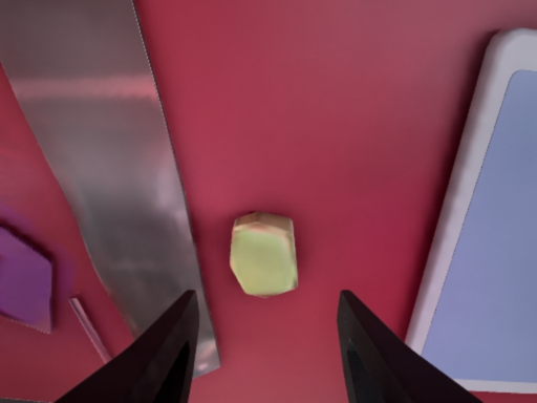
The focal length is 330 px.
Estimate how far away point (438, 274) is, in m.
0.134
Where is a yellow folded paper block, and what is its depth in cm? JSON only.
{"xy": [261, 262], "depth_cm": 13.0}
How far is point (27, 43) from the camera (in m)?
0.100
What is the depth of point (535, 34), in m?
0.093
